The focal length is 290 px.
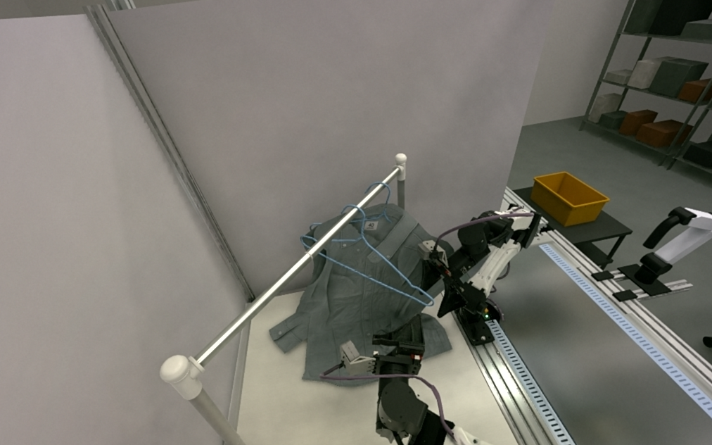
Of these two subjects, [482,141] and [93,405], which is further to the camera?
[482,141]

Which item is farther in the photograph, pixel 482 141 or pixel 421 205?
pixel 421 205

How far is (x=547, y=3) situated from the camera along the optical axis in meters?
0.725

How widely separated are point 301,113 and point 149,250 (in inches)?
19.44

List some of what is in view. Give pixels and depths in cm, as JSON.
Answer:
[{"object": "silver clothes rack", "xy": [181, 378], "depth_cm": 35.4}, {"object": "yellow crate", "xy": [561, 203], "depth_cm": 174.7}]

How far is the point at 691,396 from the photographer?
2.428 ft

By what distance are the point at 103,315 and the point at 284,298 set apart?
2.206 ft

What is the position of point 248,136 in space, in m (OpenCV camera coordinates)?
(-0.297, -0.239, 0.792)

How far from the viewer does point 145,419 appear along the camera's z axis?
1.734ft

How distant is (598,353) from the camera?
2.774ft

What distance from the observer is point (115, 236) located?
0.538 metres

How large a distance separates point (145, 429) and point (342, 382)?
485 mm

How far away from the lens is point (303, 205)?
95.9 cm

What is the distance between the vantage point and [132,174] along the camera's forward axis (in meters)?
0.617

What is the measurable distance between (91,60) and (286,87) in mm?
384

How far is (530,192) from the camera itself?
2088mm

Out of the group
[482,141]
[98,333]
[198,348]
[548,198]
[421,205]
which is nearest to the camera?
[98,333]

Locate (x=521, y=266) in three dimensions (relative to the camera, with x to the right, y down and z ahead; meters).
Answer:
(0.649, 0.172, 1.122)
